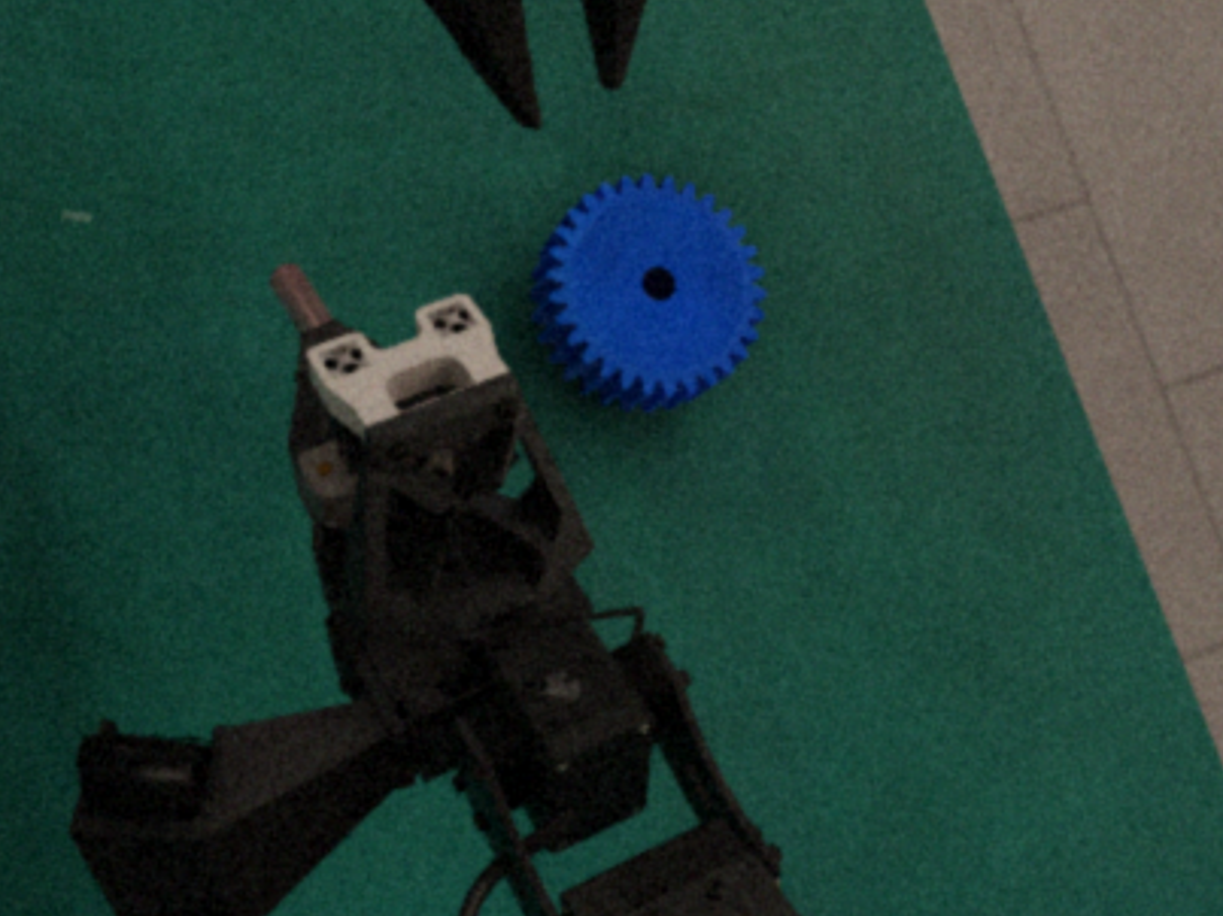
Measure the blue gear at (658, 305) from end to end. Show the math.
Real span ≈ 9.7 cm
Edges: (558, 221), (733, 367)
Apparent span = √((733 - 558)² + (367 - 221)²) = 228 px
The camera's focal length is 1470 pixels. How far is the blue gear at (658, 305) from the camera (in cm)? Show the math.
Distance = focal length · real span / apparent span = 1470 · 9.7 / 228 = 62.5 cm
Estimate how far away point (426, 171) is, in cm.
65.5
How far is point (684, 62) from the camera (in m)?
0.69
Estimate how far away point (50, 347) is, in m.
0.60
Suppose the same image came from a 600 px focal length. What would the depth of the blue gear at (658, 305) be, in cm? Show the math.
Distance = focal length · real span / apparent span = 600 · 9.7 / 228 = 25.5 cm
